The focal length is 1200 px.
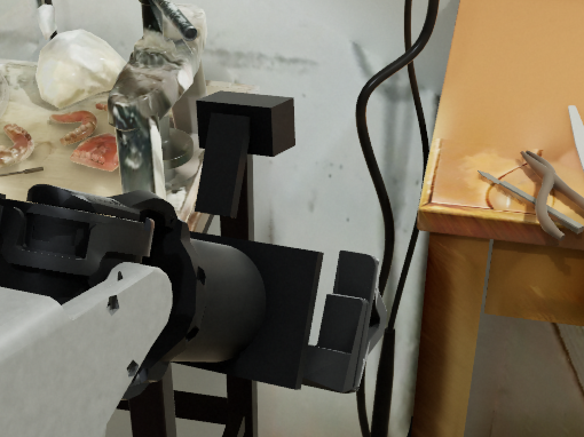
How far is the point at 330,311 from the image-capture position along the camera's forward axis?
574mm

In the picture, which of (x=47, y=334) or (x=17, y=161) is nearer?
(x=47, y=334)

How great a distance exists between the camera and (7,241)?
443 mm

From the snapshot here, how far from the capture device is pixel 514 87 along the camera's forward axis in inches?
39.61

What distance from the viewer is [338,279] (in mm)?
581

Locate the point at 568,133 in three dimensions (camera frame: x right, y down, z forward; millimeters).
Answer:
(219, -68, 948)

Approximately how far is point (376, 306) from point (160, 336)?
14.4 cm

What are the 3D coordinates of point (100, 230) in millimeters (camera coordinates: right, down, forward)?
(-71, 4, 446)

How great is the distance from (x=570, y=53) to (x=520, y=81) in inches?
2.90

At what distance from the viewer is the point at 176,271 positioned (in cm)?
51.2

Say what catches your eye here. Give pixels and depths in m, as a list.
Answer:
- pliers (549, 177): 0.875 m

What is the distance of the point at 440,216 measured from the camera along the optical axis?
0.863 m

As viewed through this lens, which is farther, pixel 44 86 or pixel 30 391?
pixel 44 86

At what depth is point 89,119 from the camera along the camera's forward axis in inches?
45.94

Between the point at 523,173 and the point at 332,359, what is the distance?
1.259 ft

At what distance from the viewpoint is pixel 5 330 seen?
15.21 inches

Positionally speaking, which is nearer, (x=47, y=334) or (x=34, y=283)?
(x=47, y=334)

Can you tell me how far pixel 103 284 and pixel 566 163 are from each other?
55.6 cm
